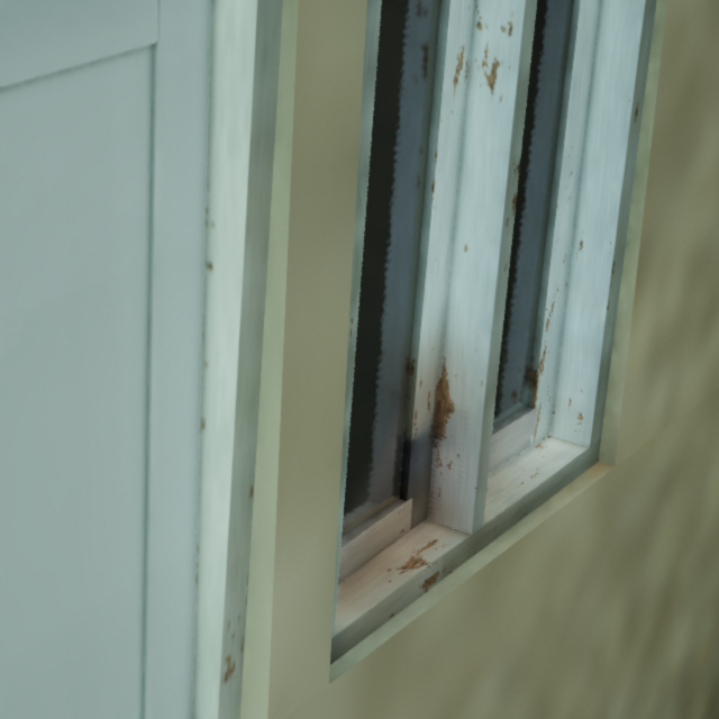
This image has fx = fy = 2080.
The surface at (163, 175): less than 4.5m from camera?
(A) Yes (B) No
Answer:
A
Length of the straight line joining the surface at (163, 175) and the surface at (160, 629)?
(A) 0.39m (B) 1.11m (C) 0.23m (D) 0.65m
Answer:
D
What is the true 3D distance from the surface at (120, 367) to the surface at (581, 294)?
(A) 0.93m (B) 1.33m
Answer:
B
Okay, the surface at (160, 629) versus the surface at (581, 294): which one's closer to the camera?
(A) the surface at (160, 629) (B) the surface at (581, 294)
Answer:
A
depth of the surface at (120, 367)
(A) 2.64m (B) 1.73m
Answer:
A
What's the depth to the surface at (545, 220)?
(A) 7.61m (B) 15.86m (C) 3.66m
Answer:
C
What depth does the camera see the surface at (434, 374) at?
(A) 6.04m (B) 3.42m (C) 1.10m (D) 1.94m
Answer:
B
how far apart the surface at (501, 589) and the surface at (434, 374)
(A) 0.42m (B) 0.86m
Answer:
A
